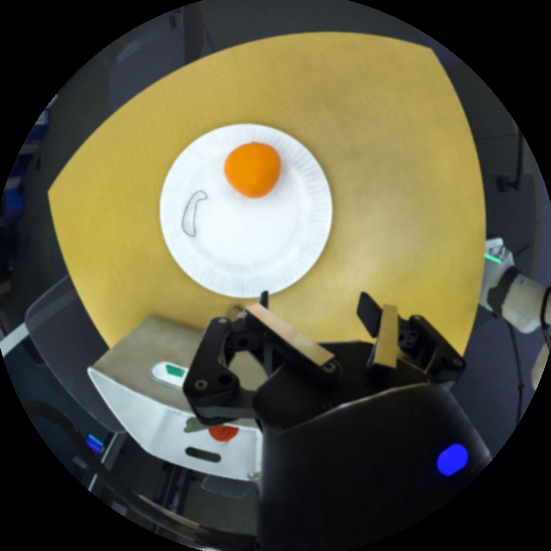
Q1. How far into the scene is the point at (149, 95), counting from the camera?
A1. The point at (149, 95) has a depth from the camera of 17 cm.

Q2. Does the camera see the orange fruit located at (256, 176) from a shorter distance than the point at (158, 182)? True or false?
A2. true

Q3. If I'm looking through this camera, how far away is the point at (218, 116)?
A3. Looking through the camera, the point at (218, 116) is about 19 cm away.

